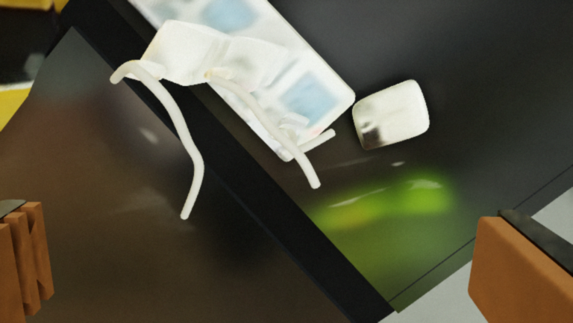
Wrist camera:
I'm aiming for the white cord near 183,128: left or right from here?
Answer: left
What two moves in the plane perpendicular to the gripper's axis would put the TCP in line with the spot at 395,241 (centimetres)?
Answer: 9.7 centimeters to the right and 13.4 centimeters down
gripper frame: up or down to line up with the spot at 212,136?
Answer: down
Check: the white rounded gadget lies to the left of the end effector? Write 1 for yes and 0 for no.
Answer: 0
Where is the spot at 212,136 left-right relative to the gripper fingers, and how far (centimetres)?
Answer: 6.1 centimeters to the left
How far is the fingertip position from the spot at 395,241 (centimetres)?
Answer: 31.7 centimeters
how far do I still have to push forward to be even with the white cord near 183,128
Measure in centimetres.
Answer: 14.1 centimeters
